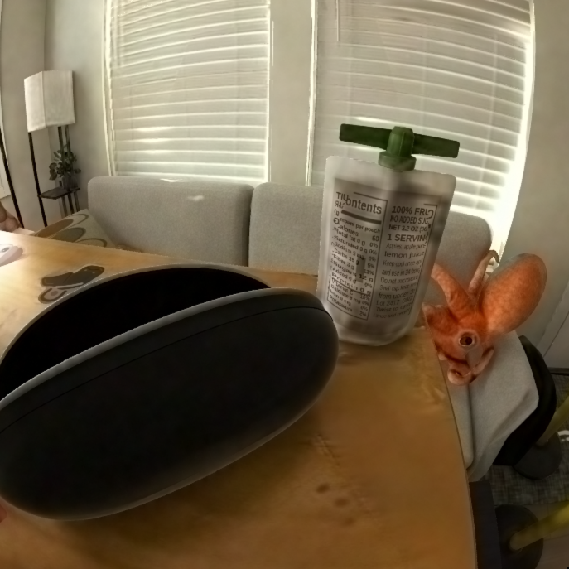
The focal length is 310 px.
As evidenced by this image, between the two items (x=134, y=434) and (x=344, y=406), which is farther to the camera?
(x=344, y=406)

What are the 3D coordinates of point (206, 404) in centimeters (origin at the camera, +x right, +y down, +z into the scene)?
(-1.9, 3.2, 7.5)

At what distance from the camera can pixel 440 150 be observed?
0.137 m

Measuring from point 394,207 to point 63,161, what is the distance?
185.5 cm

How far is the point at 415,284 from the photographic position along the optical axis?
173 mm

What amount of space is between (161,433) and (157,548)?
0.071m

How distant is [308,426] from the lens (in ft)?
0.470

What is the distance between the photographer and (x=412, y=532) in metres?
0.094

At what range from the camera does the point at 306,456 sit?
0.422 feet

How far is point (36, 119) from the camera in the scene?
43.67 inches

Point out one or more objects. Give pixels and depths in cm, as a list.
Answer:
- black oval case (192, 367): 7.6 cm
- pouch (408, 214): 15.4 cm
- shelf lamp (48, 112): 109.7 cm

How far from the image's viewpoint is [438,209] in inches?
6.04

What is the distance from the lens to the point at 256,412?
0.087 metres

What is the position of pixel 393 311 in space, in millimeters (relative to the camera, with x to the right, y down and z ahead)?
(64, 17, 176)

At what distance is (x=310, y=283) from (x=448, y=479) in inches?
6.99

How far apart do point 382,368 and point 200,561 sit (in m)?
0.140

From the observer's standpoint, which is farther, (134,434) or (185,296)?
(185,296)

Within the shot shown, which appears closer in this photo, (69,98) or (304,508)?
(304,508)
